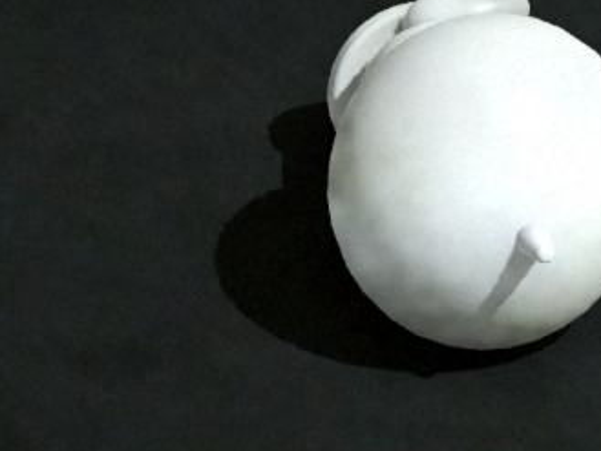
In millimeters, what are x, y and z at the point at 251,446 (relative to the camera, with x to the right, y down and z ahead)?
(-7, 31, 569)

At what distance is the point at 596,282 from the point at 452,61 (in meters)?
0.039

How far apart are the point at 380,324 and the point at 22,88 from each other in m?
0.080

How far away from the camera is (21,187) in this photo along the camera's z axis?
2.018 feet

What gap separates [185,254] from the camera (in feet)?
1.984

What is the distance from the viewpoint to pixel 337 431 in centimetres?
57.1

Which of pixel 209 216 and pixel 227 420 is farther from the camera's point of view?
pixel 209 216

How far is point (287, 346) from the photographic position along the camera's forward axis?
0.588m

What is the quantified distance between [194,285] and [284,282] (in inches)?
0.53

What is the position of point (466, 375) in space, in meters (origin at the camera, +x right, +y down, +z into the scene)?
(0.024, 0.022, 0.582)

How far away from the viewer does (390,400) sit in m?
0.577

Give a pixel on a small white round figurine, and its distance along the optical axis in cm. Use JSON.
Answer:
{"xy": [459, 157], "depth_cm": 56.1}

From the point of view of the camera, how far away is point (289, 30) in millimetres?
650

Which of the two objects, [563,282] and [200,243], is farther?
[200,243]

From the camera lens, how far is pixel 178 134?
628 mm

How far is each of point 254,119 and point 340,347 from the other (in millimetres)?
56

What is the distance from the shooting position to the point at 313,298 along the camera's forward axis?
1.959ft
